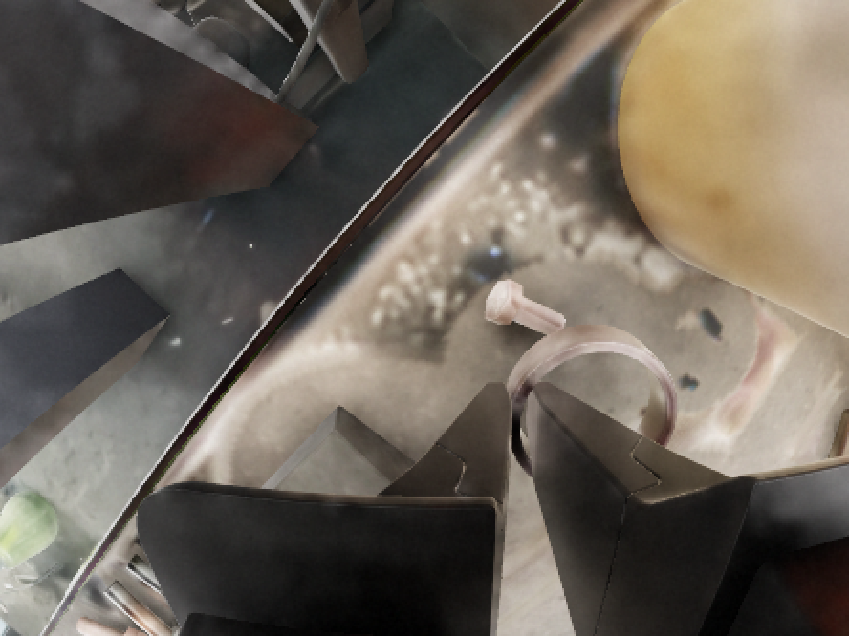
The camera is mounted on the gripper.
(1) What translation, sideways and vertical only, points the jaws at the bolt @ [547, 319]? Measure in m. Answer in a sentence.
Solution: To line the gripper up with the bolt @ [547, 319], it should move 0.010 metres to the right and 0.013 metres up.
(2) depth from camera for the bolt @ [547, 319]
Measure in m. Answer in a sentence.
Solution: Along the camera's viewing axis, the bolt @ [547, 319] is 0.123 metres out.
